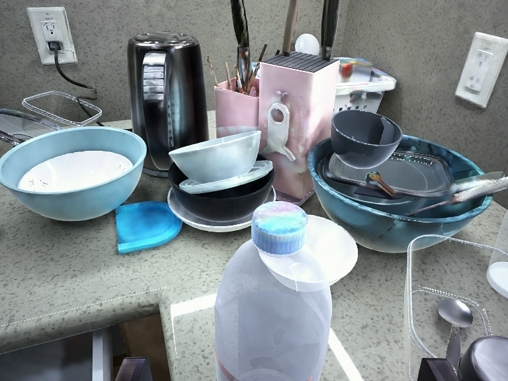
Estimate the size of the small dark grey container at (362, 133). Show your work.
True size: about 10.1 cm
Opposite edges: (331, 138), (402, 138)
Size in the image = 402 - 331 = 71 px
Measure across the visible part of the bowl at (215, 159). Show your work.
True size: about 12.4 cm
Opposite edges: (179, 168), (258, 150)
Size in the image = sqrt((258 - 179)^2 + (168 - 150)^2) = 81 px
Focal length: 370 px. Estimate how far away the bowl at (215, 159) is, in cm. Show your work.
Depth = focal length * true size / size in the image = 370 * 12.4 / 81 = 56.6 cm
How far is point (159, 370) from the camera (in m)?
0.612
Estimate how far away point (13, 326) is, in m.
0.439
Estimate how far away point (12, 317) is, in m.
0.448
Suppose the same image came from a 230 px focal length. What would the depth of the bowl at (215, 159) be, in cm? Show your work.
Depth = focal length * true size / size in the image = 230 * 12.4 / 81 = 35.2 cm
